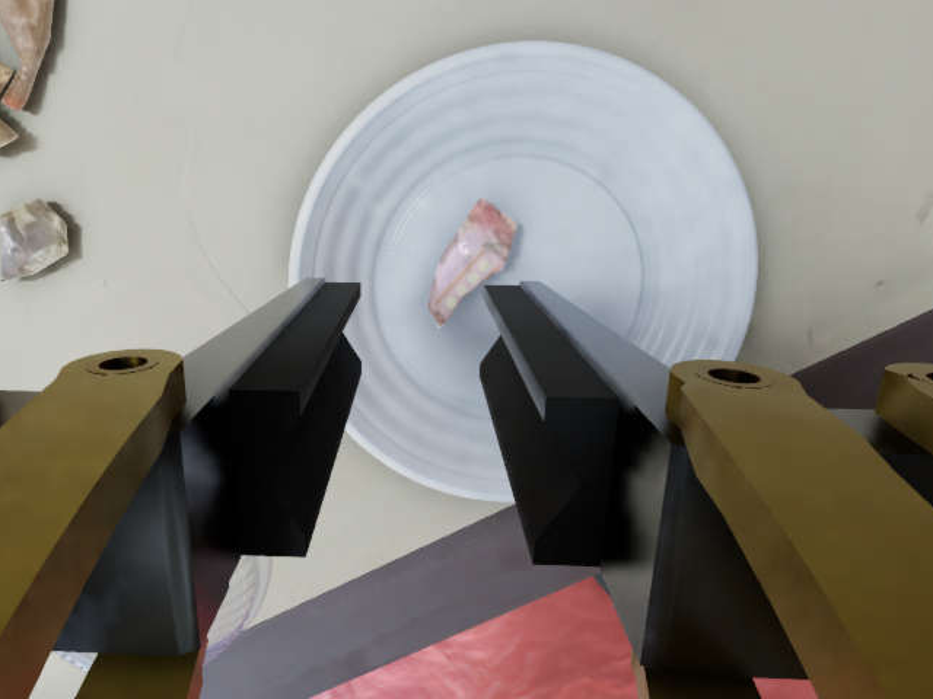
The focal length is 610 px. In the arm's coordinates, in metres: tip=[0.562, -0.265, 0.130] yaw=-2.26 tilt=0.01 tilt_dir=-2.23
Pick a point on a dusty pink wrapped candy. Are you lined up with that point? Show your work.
Dusty pink wrapped candy: pixel (34, 26)
Going straight down, the gripper lands at: (420, 286)
Gap right in the picture ~ -0.102 m
Gap up in the picture ~ 0.069 m
Picture right, in the arm's axes = (cos(yaw), sin(yaw)) = (cos(-2.26), sin(-2.26)) = (-0.636, -0.772)
Picture up, in the arm's axes = (-sin(yaw), cos(yaw)) = (0.772, -0.636)
Move = gap right * picture right + gap up * picture up = -0.102 * (-0.636, -0.772) + 0.069 * (0.772, -0.636) = (0.118, 0.035) m
Goal = tip + move = (0.562, -0.265) + (0.118, 0.035) = (0.680, -0.230) m
Distance to move = sqrt(0.118**2 + 0.035**2) = 0.123 m
Lined up (within 0.02 m)? 0.123 >= 0.02, so no
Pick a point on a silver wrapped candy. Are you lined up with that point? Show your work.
Silver wrapped candy: pixel (25, 255)
Going straight down, the gripper lands at: (420, 286)
Gap right in the picture ~ -0.114 m
Gap up in the picture ~ 0.009 m
Picture right, in the arm's axes = (cos(yaw), sin(yaw)) = (cos(-2.26), sin(-2.26)) = (-0.636, -0.772)
Picture up, in the arm's axes = (-sin(yaw), cos(yaw)) = (0.772, -0.636)
Move = gap right * picture right + gap up * picture up = -0.114 * (-0.636, -0.772) + 0.009 * (0.772, -0.636) = (0.079, 0.082) m
Goal = tip + move = (0.562, -0.265) + (0.079, 0.082) = (0.641, -0.183) m
Distance to move = sqrt(0.079**2 + 0.082**2) = 0.114 m
Lined up (within 0.02 m)? 0.114 >= 0.02, so no
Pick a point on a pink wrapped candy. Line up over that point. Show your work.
Pink wrapped candy: pixel (478, 232)
Going straight down, the gripper lands at: (420, 286)
Gap right in the picture ~ 0.016 m
Gap up in the picture ~ 0.017 m
Picture right, in the arm's axes = (cos(yaw), sin(yaw)) = (cos(-2.26), sin(-2.26)) = (-0.636, -0.772)
Picture up, in the arm's axes = (-sin(yaw), cos(yaw)) = (0.772, -0.636)
Move = gap right * picture right + gap up * picture up = 0.016 * (-0.636, -0.772) + 0.017 * (0.772, -0.636) = (0.003, -0.023) m
Goal = tip + move = (0.562, -0.265) + (0.003, -0.023) = (0.565, -0.288) m
Distance to move = sqrt(0.003**2 + (-0.023)**2) = 0.023 m
Lined up to begin with (within 0.02 m)? 0.023 >= 0.02, so no
